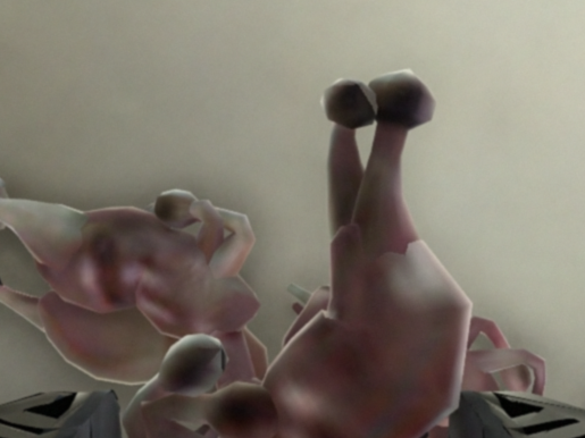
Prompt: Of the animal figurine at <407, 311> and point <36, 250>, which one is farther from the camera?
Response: The more distant is point <36, 250>.

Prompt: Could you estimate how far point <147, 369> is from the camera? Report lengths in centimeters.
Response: 13.5 cm, roughly.

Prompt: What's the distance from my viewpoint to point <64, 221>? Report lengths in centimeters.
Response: Around 12.9 cm.

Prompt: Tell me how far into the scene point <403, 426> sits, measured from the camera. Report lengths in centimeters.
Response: 7.1 cm or so.

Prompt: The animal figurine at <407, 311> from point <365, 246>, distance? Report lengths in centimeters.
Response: Straight line: 0.6 cm.

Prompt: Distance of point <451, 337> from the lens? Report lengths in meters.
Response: I'd say 0.071 m.

